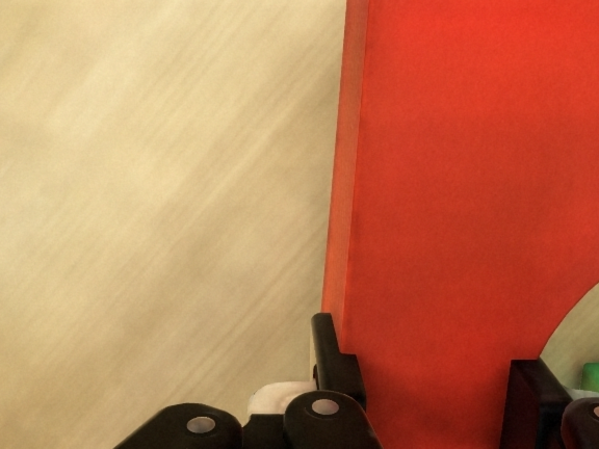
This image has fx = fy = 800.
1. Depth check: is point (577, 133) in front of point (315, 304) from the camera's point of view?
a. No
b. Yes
b. Yes
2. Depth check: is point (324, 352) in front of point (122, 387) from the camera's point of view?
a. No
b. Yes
b. Yes
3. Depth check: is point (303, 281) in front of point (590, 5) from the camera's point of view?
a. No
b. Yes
a. No
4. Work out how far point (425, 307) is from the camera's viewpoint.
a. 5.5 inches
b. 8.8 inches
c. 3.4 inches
a. 5.5 inches
